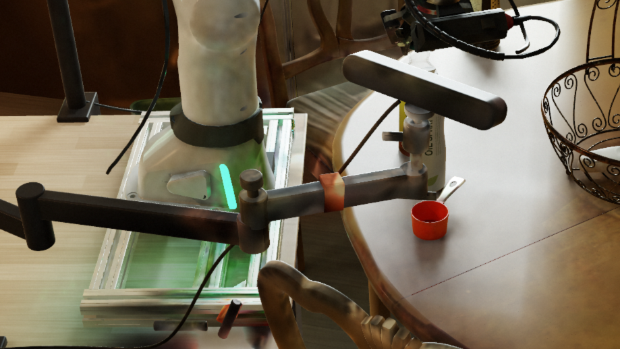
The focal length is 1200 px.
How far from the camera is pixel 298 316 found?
1941 millimetres

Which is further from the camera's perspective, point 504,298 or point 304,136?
point 304,136

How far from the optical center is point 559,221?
175.0 cm

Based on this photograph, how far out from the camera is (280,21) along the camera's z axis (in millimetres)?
3231

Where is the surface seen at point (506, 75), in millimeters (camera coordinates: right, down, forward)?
(344, -172, 2099)

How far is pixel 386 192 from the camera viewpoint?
1.234 meters

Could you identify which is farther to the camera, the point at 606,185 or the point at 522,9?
the point at 522,9

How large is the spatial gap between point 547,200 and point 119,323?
0.654 meters

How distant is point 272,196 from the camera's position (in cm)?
120.1

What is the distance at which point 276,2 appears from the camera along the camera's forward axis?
320.2cm

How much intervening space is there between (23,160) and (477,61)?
31.97 inches

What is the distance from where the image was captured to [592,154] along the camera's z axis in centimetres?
168.1

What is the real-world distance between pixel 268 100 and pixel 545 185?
1654 millimetres

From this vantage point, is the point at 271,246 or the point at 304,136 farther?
the point at 304,136

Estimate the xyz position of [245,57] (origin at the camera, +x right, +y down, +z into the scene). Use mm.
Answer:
(-88, -159, 1631)

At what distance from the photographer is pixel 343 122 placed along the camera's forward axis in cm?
200.5

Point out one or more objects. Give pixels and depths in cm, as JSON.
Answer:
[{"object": "red measuring cup", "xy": [424, 216], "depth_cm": 176.0}]

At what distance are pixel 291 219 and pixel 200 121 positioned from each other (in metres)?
0.238
